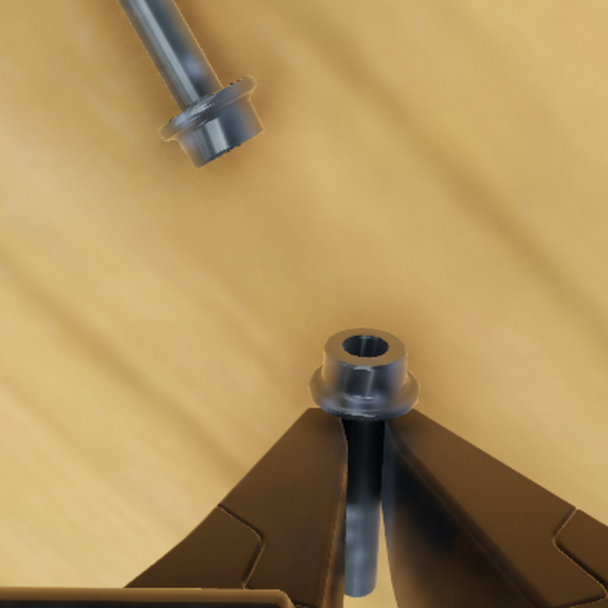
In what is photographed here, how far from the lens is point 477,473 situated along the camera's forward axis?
85 mm

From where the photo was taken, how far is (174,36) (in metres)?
0.097

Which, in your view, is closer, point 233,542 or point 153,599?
point 153,599

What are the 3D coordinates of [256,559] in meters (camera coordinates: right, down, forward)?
(-0.004, 0.020, 0.067)

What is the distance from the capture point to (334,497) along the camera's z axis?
7.9 cm

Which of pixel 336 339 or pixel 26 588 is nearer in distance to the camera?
pixel 26 588

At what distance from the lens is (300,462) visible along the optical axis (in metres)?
0.088

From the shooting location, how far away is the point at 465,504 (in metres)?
0.078

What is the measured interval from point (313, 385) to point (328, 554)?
0.036 m

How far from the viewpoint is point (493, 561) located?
68 mm

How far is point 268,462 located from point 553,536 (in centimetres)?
2.8

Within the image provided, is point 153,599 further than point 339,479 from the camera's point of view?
No

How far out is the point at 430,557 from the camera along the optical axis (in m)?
0.085

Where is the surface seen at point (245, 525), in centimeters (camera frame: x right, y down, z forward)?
(-0.5, 1.8, 7.2)

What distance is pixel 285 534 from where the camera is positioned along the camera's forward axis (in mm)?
70
